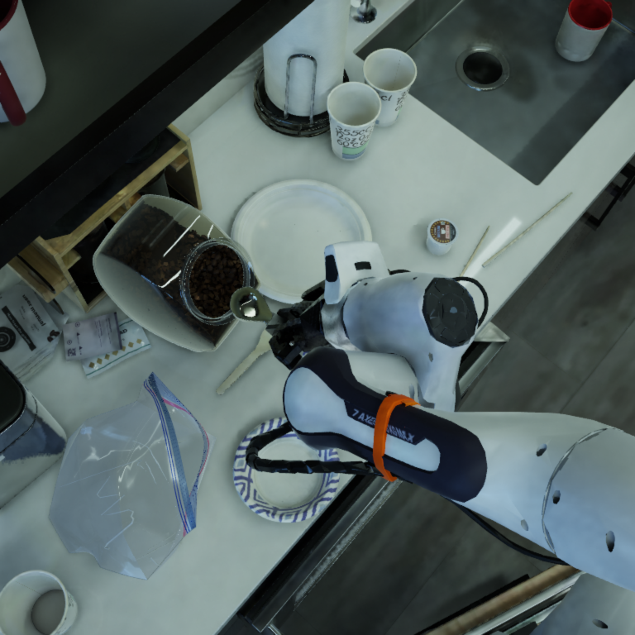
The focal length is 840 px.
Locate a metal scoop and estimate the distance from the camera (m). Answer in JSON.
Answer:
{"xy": [245, 299], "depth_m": 1.138}

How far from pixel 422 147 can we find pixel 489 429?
86.9cm

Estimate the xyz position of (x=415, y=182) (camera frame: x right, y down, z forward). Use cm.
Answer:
(16.6, -22.9, 142.3)

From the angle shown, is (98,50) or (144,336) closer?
(98,50)

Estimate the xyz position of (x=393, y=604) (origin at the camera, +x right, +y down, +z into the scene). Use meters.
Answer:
(0.178, 0.676, 1.977)

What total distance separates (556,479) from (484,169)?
2.962 feet

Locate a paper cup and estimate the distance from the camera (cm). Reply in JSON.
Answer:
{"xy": [382, 73], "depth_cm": 142.9}

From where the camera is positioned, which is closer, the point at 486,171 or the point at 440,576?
the point at 486,171

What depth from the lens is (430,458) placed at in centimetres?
68.5

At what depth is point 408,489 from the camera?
2083 millimetres

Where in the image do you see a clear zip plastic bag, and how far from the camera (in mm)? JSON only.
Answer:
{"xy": [104, 509], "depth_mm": 1111}

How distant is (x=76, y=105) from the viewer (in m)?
0.676

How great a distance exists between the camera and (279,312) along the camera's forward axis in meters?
1.114

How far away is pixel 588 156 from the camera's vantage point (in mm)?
1457

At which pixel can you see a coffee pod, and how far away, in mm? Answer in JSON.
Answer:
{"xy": [446, 236], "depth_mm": 1334}

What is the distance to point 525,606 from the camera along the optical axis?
48.16 inches

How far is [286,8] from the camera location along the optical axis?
29.74 inches

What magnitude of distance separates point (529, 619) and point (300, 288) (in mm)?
598

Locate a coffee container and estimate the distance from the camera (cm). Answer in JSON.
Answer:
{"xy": [174, 308], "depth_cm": 115.1}

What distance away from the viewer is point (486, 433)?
668 mm

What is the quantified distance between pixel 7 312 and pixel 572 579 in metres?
0.940

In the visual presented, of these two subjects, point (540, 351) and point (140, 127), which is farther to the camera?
point (540, 351)
